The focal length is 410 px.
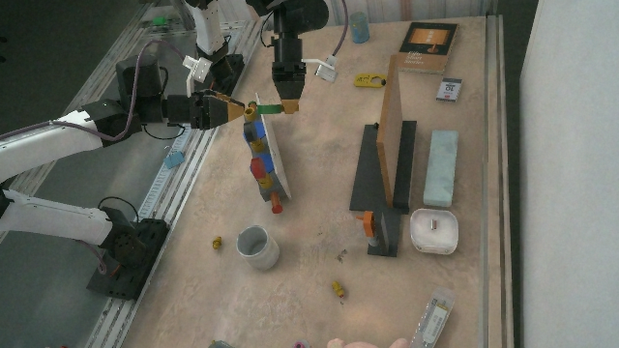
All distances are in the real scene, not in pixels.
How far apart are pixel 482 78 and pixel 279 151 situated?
556 millimetres

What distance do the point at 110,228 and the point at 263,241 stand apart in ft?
1.037

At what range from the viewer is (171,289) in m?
0.915

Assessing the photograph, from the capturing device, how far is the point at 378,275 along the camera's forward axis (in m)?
0.819

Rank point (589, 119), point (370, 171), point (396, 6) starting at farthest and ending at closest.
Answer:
point (396, 6), point (370, 171), point (589, 119)

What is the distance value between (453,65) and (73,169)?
1.147 m

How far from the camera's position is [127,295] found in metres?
0.900

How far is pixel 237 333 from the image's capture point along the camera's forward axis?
2.690 feet

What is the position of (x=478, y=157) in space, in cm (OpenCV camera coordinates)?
(38.0, -3.8, 92.0)

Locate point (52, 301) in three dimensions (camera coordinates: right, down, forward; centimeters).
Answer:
(-61.4, 30.4, 97.7)

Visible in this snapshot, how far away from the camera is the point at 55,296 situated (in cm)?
98.3

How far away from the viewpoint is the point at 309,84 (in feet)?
3.930

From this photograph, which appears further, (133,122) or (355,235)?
(355,235)

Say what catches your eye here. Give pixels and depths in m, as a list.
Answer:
- light teal case [439, 185]: 0.873 m
- upright wooden board [392, 155]: 0.831 m
- light grey cup [268, 252]: 0.848 m

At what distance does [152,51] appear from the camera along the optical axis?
1516 mm

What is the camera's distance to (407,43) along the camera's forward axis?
1.174 m

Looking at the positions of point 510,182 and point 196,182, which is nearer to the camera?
point 196,182

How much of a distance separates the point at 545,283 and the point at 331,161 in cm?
53.6
